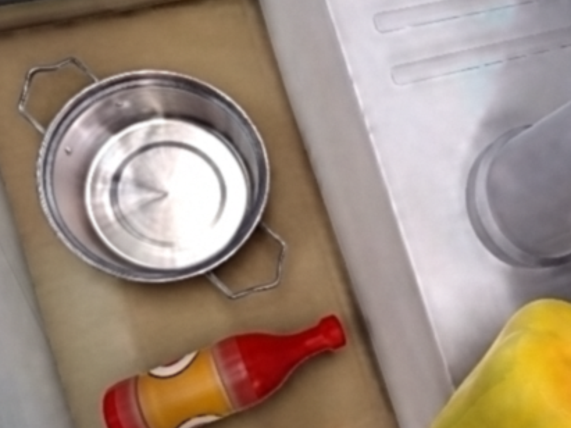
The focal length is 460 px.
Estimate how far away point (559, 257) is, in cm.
15.4
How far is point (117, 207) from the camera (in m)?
0.227
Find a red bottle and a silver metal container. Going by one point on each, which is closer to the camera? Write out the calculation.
Red bottle: pixel (224, 370), depth ≈ 19.7 cm
Silver metal container: pixel (141, 139), depth ≈ 23.4 cm
Compare the depths: 19.7 < 23.4
Closer to the camera: red bottle
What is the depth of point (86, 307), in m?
0.220
